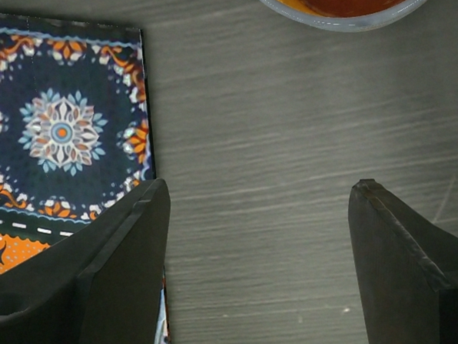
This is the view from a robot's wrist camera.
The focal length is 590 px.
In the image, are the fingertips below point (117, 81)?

yes

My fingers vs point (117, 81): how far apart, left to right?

7.2 cm to the left

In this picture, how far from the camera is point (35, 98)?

32.8 cm

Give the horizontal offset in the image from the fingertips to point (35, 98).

12.0 cm to the left

